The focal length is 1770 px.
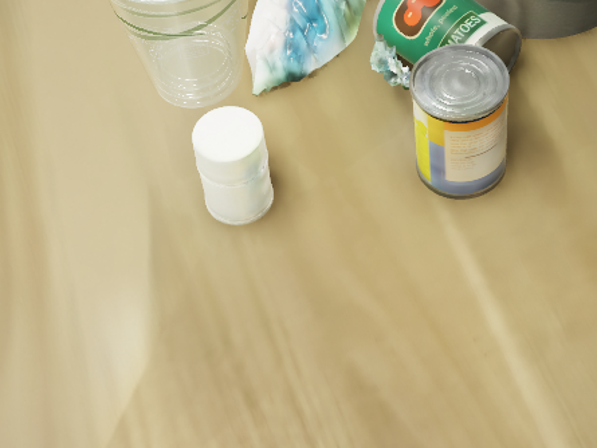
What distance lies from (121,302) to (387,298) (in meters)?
0.130

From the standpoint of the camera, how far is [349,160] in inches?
35.67

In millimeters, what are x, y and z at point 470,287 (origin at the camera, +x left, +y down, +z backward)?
(-83, 31, -855)

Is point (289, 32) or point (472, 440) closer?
point (472, 440)

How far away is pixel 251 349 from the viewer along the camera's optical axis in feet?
2.771

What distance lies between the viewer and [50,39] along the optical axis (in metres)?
0.973

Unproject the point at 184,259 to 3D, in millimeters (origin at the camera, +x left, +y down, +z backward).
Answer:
(57, 18, -879)

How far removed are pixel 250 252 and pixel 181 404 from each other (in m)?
0.090

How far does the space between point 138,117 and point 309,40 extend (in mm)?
99

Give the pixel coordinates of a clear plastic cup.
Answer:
(193, 27)

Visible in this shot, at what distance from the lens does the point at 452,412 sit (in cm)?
81.6

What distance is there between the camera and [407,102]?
925mm

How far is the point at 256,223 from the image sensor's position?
0.888 m

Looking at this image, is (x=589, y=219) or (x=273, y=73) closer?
(x=589, y=219)

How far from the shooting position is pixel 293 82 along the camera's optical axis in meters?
0.940

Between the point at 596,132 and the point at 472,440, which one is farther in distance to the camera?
the point at 596,132

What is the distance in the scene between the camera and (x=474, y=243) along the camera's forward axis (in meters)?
0.870

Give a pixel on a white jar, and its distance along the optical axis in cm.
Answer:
[223, 173], 85.3 cm

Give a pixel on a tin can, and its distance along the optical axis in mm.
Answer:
[470,130], 841 mm

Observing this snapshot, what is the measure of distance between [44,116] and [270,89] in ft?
0.397
